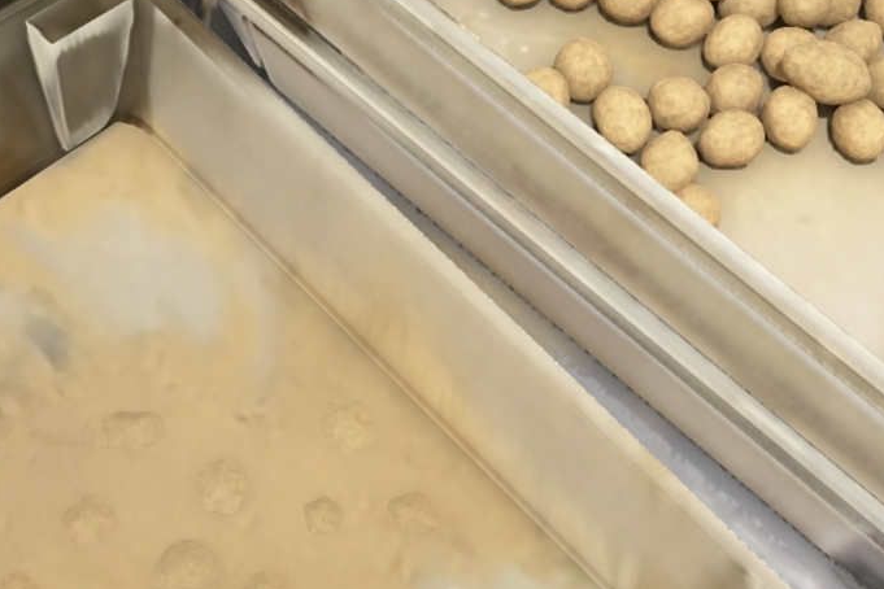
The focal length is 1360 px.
How far away does the breaded ball seen at (849, 74) sit from the point where this was shot? -> ~63.9 cm
From this photo, how wide is the breaded ball seen at (849, 74)? -> ~4.0 cm
